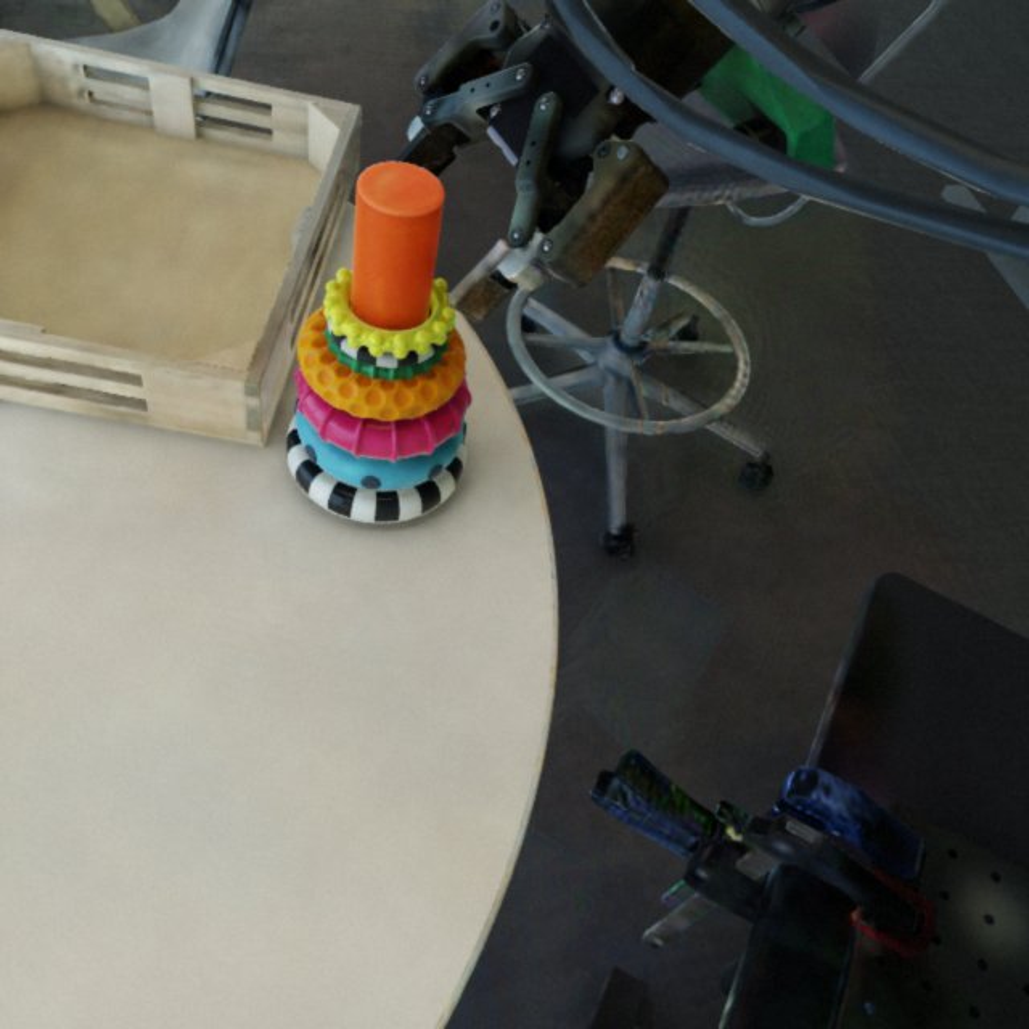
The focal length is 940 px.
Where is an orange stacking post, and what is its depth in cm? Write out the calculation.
Pixel: (404, 224)
Edge pixels: (393, 331), (401, 162)
Size in pixels = sqrt((401 - 393)^2 + (331 - 162)^2) = 169 px
Actual size: about 7.8 cm
Distance from the camera = focal length * actual size / size in pixels = 940 * 7.8 / 169 = 43.4 cm
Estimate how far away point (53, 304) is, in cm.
60.0
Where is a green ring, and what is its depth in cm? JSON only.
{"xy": [333, 348], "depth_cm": 47.9}
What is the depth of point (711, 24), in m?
0.382
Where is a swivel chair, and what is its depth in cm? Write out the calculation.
Pixel: (619, 348)
Edge pixels: (506, 325), (749, 356)
Size in pixels = sqrt((749 - 506)^2 + (356 - 325)^2) = 245 px
Actual size: about 50.0 cm
Distance from the camera = focal length * actual size / size in pixels = 940 * 50.0 / 245 = 191.8 cm
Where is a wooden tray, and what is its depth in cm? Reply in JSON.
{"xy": [172, 264], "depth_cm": 64.1}
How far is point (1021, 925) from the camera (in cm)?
50.9
